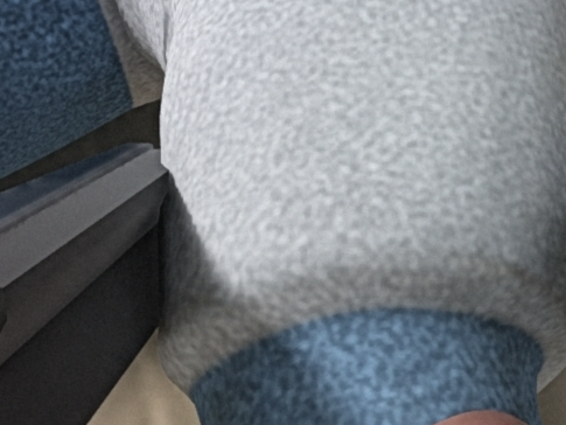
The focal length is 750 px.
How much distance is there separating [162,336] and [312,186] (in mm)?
29

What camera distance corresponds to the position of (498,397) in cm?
9.0

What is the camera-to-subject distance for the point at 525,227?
9.1 centimetres

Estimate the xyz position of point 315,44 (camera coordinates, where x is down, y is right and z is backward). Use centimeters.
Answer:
(-2.3, 0.5, -10.3)

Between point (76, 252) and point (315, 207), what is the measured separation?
0.028m

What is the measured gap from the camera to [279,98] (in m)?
0.101

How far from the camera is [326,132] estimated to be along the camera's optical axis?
0.315ft

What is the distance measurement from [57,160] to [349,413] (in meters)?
0.181

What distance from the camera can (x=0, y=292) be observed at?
0.211ft

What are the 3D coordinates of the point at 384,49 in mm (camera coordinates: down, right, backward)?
(-22, 14, -100)

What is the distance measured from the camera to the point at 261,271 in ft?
0.299

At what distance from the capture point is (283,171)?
9.6cm

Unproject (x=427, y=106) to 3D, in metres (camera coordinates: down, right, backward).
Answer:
(-0.013, 0.018, -0.095)

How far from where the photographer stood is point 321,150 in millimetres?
95

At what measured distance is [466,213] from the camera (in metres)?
0.089
